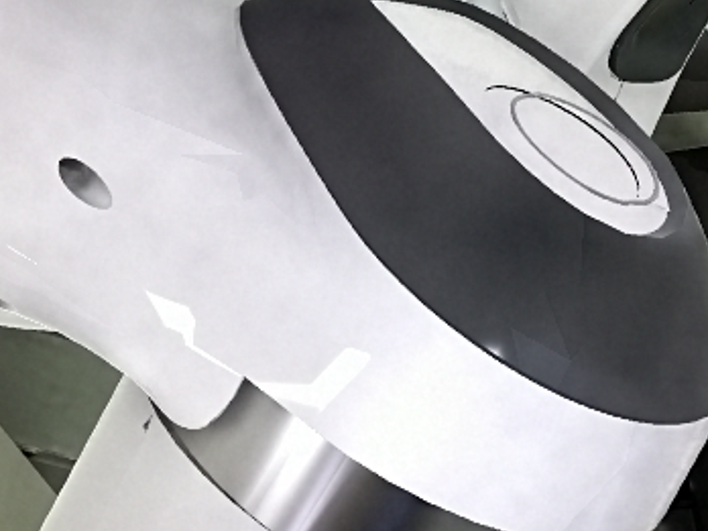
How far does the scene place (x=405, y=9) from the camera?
54.8cm

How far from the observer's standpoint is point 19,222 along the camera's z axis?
516 mm

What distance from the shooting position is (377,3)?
54.3 cm

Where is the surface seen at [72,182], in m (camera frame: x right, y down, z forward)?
(-0.048, -0.014, 0.517)

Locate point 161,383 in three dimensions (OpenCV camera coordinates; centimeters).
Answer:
(-3.2, 2.0, 51.6)

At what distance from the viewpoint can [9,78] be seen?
51.4 cm

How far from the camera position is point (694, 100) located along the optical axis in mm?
668

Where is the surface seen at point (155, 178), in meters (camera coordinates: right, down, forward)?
(-0.033, -0.015, 0.512)

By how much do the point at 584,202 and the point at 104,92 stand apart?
83 millimetres

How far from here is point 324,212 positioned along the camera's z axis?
0.505 metres

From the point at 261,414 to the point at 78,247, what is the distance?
42mm

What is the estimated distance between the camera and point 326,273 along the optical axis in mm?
501

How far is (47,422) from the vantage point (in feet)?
3.711

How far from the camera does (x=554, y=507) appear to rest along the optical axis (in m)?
0.506
